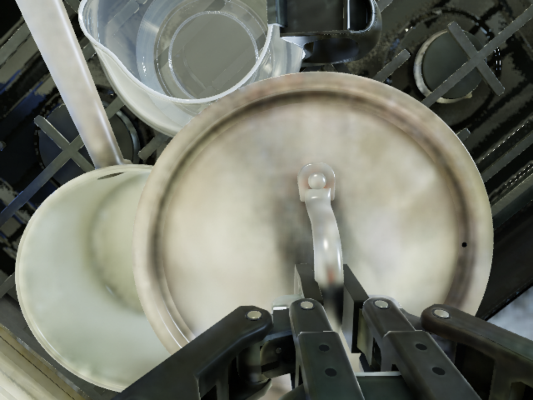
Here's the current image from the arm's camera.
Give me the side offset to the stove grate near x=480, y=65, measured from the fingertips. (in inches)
right: 7.5
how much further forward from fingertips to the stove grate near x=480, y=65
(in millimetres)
205
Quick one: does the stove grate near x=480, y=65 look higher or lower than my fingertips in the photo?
higher
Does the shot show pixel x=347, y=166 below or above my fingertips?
above
